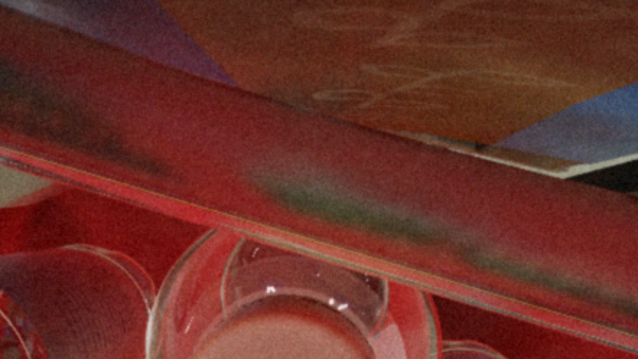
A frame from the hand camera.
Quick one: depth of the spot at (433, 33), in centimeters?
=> 19cm.
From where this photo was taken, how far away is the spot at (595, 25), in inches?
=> 7in.
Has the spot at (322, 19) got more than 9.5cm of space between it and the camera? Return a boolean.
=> True
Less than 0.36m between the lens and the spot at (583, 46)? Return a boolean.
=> True
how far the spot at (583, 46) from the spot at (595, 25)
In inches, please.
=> 1in.
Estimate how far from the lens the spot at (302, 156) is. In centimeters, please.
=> 3cm.
